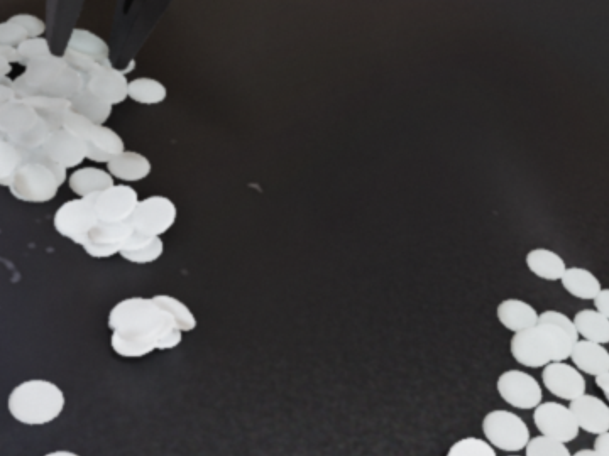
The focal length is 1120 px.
estimated depth of the surface at [559, 390]: 391 mm
the surface at [176, 340]–the surface at [513, 325] distance: 123 mm
the surface at [176, 340] z distance from camera: 372 mm
the surface at [85, 97] distance to camera: 444 mm
range to the surface at [43, 103]: 431 mm
